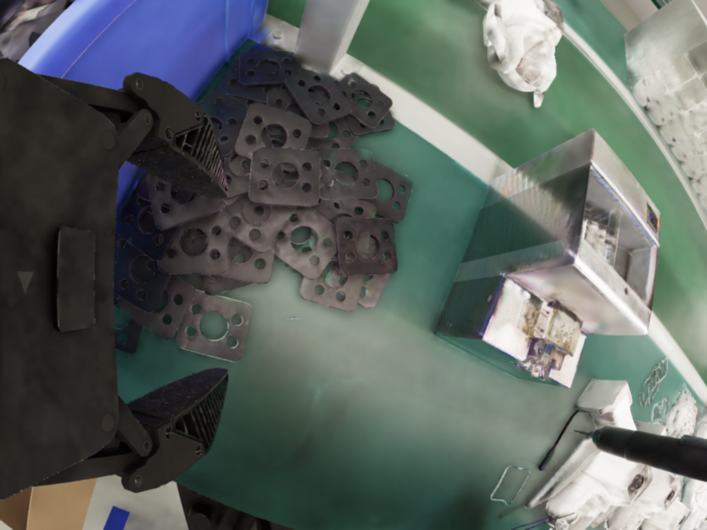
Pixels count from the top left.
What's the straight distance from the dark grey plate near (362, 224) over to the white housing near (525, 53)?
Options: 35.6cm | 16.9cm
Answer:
35.6cm
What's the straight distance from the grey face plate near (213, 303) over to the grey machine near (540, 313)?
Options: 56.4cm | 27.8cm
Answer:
27.8cm
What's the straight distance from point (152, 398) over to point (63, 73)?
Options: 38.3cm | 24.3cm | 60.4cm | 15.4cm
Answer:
15.4cm
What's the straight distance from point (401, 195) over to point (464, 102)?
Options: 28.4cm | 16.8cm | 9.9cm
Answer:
16.8cm
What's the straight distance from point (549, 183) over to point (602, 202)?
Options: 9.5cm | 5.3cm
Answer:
5.3cm
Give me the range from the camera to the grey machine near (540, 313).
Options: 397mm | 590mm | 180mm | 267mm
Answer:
267mm
